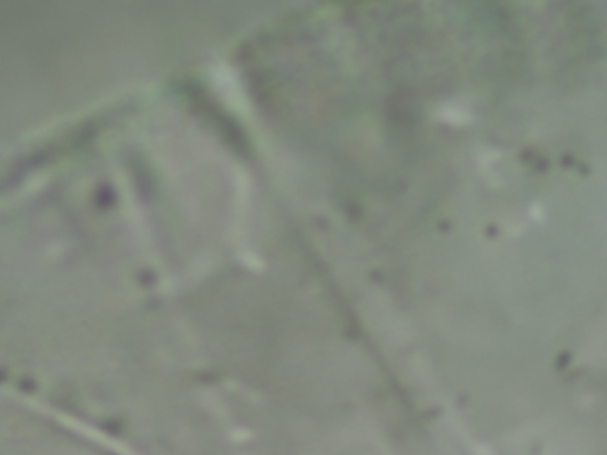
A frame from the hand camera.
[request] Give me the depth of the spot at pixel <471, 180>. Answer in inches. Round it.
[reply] 6 in
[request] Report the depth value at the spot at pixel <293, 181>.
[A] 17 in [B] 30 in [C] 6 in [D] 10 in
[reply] C
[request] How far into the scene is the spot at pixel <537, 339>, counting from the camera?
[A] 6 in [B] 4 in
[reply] A
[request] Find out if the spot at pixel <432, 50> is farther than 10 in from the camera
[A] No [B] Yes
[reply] A
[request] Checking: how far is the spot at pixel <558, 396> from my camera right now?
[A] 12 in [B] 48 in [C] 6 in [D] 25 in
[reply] C
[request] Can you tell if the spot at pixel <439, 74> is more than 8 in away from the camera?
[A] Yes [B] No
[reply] B
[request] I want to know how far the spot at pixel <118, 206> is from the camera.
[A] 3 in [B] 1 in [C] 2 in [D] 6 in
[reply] D
